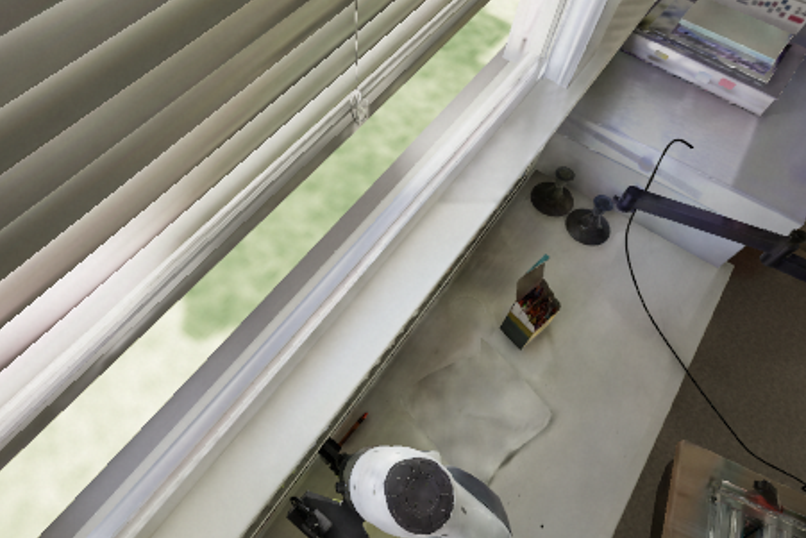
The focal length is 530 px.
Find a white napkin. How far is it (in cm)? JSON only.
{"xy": [474, 395], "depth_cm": 95.1}
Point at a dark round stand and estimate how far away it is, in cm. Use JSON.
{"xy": [590, 227], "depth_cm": 111.8}
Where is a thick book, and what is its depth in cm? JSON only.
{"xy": [671, 63], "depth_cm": 107.4}
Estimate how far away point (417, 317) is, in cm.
99.7
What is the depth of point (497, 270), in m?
1.088
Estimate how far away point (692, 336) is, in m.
1.018
